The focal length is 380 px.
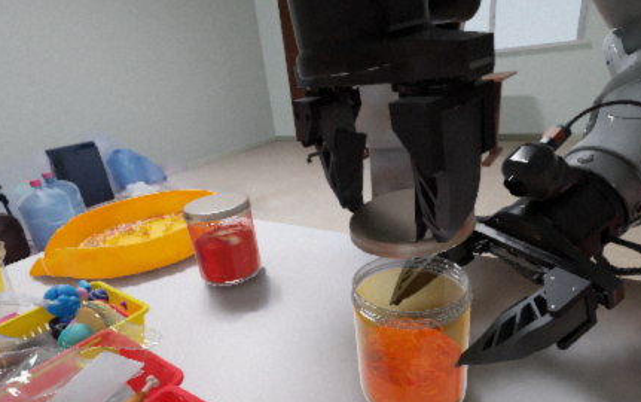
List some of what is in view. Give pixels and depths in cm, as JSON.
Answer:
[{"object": "orange bowl", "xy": [87, 259], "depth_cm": 54.4}]

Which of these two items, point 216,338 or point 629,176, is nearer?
point 629,176

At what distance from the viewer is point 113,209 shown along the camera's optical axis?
74.4cm

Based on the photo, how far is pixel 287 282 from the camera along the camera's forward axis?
19.04 inches

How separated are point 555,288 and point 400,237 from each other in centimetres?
10.9

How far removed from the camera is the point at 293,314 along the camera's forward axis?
414 mm

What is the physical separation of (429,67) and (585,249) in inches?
8.13

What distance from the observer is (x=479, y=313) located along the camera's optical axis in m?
0.378

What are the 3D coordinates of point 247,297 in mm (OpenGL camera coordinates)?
(-89, -118, -461)

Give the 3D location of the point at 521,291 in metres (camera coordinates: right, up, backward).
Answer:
(0.218, -0.099, -0.406)

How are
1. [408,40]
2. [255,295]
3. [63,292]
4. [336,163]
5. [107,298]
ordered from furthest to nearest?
[255,295] → [107,298] → [63,292] → [336,163] → [408,40]

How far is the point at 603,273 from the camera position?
0.799 feet

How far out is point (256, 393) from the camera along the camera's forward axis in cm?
31.1

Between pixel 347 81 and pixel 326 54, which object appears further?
pixel 347 81

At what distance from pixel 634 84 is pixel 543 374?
0.258 meters

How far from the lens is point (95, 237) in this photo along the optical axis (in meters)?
0.691

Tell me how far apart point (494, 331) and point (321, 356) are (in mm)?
163

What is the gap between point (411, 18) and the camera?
0.589 ft
